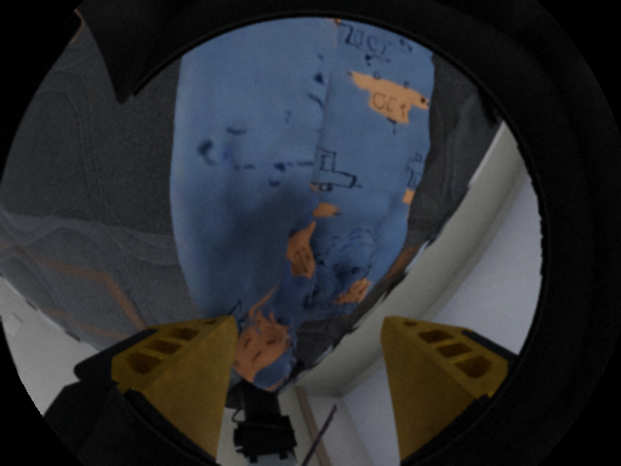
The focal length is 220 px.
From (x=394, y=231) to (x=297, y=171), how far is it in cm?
19.5

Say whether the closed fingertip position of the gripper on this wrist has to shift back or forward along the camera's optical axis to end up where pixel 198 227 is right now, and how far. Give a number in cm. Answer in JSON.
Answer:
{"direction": "back", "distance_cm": 2.2}

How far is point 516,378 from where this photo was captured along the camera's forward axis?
8 mm

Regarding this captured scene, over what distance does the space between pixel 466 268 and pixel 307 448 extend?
58.46 inches

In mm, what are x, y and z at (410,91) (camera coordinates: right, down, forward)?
(109, -153, 193)

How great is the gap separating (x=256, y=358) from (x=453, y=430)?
11.6 centimetres

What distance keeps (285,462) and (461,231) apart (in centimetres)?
136.1

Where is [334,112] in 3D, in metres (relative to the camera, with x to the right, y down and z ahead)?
(0.022, -0.111, 0.185)

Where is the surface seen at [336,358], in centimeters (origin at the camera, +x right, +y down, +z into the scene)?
(16.5, 79.3, 125.7)

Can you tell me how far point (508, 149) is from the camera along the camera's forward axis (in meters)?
1.010

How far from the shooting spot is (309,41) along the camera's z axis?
0.242 ft

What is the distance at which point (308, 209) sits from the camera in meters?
0.195

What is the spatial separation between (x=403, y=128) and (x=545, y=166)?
9.34 inches

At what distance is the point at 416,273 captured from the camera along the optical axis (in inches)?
44.56

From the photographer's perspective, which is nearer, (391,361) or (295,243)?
(391,361)

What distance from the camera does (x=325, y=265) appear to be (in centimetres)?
24.6

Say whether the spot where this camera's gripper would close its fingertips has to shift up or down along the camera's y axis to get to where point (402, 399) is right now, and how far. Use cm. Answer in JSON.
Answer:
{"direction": "down", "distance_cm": 2.0}

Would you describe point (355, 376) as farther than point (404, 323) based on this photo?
Yes

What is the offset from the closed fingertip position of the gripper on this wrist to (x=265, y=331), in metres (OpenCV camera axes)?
(-0.027, 0.020, 0.037)

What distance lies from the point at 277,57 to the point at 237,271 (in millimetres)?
90

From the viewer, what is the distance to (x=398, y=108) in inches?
7.70

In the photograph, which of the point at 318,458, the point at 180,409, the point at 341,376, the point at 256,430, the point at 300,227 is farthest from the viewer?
the point at 341,376

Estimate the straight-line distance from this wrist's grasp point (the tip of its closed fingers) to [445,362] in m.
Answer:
0.060

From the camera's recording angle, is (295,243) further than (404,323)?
Yes

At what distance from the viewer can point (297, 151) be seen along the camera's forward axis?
9.5cm

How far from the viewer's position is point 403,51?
0.172m

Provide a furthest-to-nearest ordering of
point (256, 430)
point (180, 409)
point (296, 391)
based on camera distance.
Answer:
point (296, 391) > point (256, 430) > point (180, 409)
